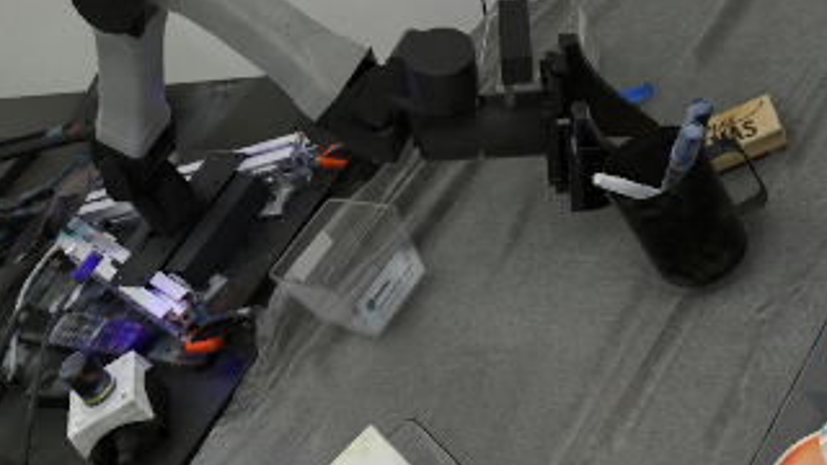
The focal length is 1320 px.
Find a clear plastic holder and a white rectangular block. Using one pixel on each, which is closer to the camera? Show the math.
Clear plastic holder: pixel (347, 244), depth ≈ 126.8 cm
White rectangular block: pixel (368, 463), depth ≈ 97.9 cm
Depths: 97.9 < 126.8
Closer to the camera: white rectangular block
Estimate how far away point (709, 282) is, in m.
1.01
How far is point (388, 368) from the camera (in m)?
1.16
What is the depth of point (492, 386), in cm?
106.7
